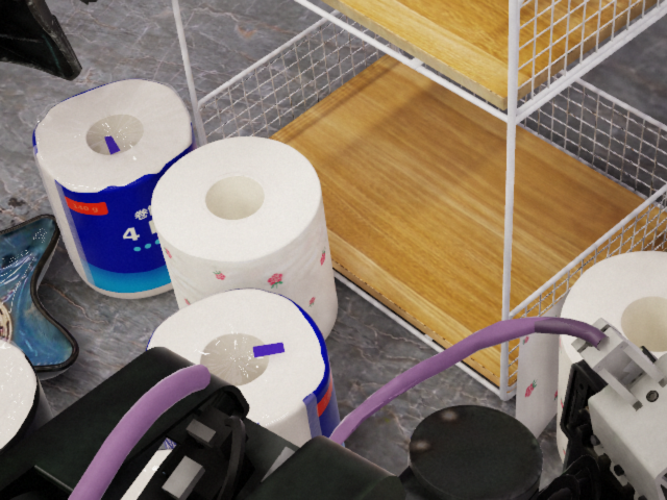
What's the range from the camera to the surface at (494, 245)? Roughly 98.4 cm from the viewpoint.
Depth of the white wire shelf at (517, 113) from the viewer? Its depth is about 73.1 cm.
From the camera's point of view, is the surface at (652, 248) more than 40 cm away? yes
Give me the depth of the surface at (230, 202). About 92.8 cm from the camera.
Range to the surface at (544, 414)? Around 88.2 cm.
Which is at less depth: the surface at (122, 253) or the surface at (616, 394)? I'd say the surface at (616, 394).
